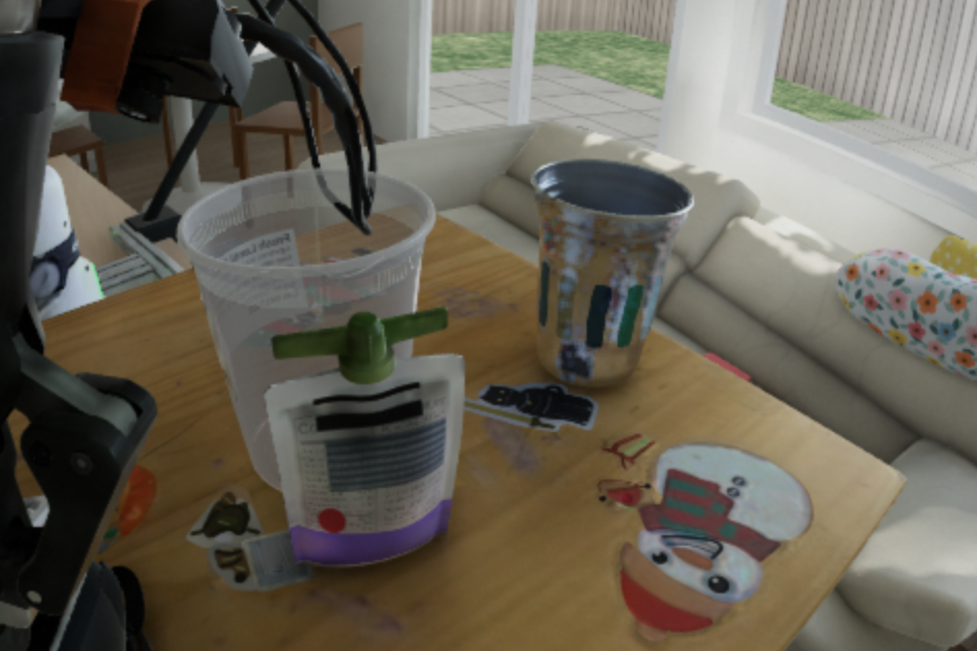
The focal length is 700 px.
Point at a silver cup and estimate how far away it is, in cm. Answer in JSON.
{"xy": [612, 238], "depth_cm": 36.8}
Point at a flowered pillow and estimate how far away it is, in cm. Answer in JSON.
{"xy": [872, 282], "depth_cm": 127.8}
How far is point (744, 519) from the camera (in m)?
0.35
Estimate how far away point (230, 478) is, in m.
0.35
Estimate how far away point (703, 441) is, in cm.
40.2
